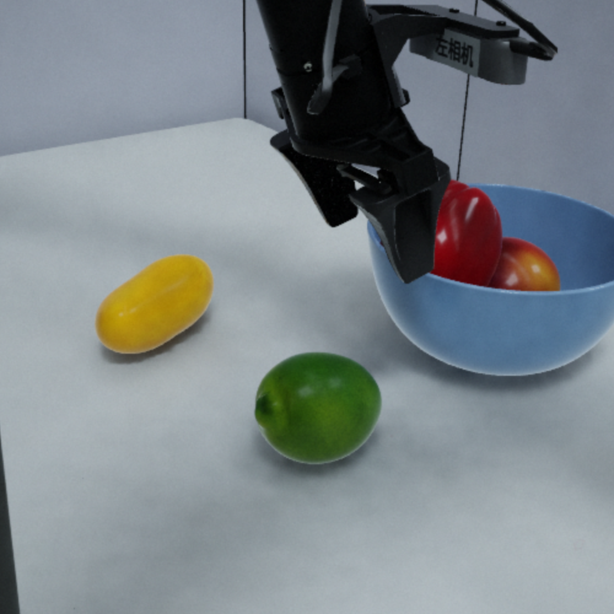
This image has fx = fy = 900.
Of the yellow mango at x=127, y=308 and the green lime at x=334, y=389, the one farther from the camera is the yellow mango.
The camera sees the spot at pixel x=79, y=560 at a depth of 490 mm.
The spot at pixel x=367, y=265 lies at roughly 825 mm from the camera.
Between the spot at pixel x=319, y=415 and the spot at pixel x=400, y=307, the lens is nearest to the spot at pixel x=319, y=415.
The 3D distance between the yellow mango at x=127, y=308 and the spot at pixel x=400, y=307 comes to 190 mm.
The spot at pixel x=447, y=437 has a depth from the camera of 594 mm.
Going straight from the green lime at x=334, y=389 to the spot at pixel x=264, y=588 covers 120 mm.
